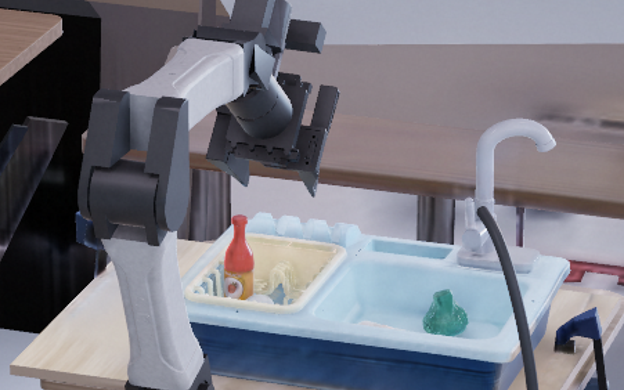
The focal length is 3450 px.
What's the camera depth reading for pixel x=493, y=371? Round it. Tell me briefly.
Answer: It's roughly 3.6 m from the lens.
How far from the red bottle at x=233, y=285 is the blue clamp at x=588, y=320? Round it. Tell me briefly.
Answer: I get 0.4 m.
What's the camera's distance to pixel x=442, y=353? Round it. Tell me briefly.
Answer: Approximately 3.6 m.
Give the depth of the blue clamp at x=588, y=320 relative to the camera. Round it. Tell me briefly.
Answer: About 3.8 m from the camera.
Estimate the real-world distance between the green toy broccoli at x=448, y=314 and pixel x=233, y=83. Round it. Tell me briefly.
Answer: Best guess: 0.5 m.
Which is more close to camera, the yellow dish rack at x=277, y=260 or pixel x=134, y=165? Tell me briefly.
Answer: Pixel x=134, y=165 is the nearer one.
